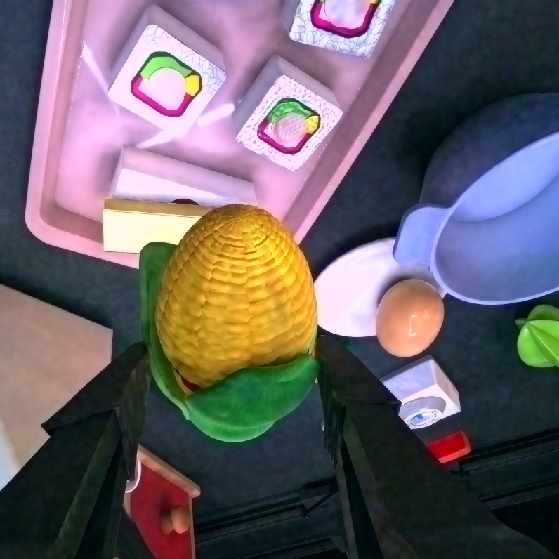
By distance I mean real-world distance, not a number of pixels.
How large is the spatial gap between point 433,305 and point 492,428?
0.317 meters

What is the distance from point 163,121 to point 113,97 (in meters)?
0.023

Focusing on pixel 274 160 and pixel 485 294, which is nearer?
pixel 274 160

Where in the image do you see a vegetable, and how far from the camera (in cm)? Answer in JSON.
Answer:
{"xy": [229, 321], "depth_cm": 10.3}

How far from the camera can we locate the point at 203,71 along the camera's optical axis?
20.8 centimetres

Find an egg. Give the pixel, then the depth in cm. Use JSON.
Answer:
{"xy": [411, 329], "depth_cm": 33.5}

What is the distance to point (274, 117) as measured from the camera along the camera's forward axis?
0.753 ft

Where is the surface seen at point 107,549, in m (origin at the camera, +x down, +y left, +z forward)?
(0.058, 0.037, 0.108)

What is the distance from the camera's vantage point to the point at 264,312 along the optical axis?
4.08 inches

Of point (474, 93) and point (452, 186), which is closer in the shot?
point (452, 186)

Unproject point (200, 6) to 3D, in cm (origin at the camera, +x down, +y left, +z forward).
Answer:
(-11.3, 3.3, 21.0)

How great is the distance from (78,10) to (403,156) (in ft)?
0.580

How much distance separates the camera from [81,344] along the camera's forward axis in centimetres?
31.3

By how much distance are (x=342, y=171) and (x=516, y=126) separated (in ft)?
0.267

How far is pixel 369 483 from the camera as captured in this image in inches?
3.77

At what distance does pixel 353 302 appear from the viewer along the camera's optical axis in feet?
1.208

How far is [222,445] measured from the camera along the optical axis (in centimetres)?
50.6

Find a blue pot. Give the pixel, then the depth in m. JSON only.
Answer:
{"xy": [534, 208], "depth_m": 0.323}

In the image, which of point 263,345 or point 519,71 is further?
point 519,71

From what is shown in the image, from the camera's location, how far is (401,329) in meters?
0.338
